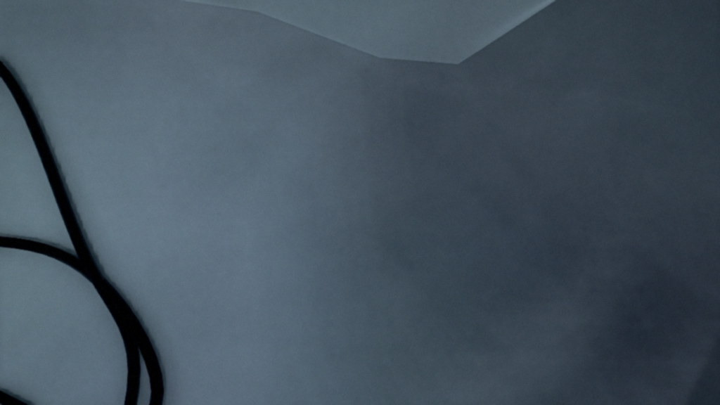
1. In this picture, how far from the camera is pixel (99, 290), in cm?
~16.4 cm
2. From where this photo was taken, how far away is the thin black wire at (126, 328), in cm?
~16.2 cm
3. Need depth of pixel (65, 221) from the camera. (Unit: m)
~0.168 m
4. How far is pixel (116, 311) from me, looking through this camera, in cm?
~16.3 cm
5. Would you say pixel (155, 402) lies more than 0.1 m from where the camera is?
yes
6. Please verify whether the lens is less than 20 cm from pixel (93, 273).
yes
